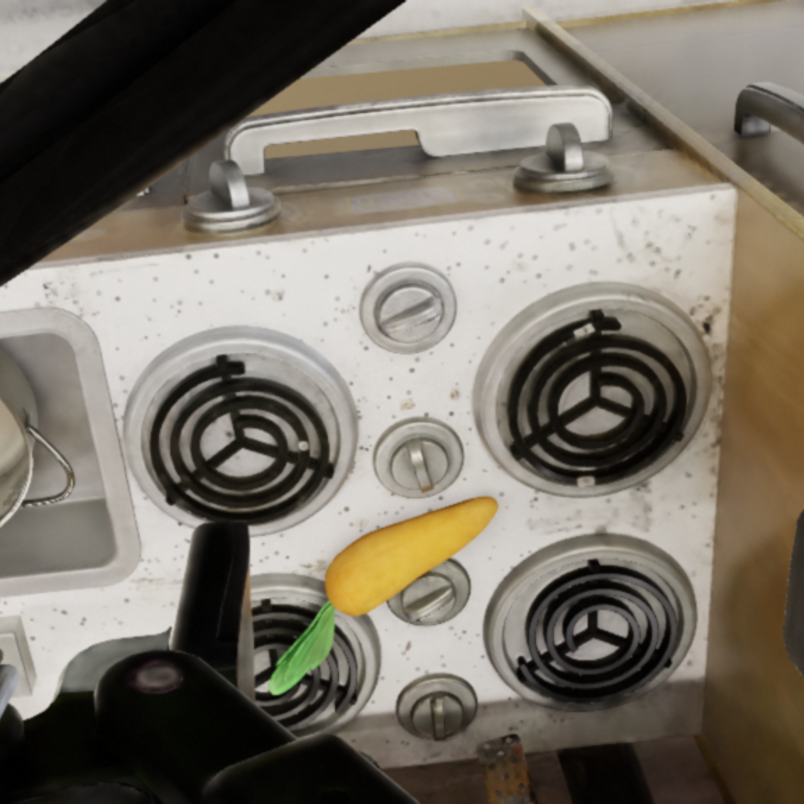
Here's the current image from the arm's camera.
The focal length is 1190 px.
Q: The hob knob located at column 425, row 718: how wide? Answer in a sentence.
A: From the image, the width of the hob knob located at column 425, row 718 is estimated at 3.6 centimetres.
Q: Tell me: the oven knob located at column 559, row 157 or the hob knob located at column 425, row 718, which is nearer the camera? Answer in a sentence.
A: Comparing the oven knob located at column 559, row 157 and the hob knob located at column 425, row 718, the smaller distance from the camera belongs to the oven knob.
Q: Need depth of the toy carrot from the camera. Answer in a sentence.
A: In camera coordinates, the toy carrot has a depth of 69.2 centimetres.
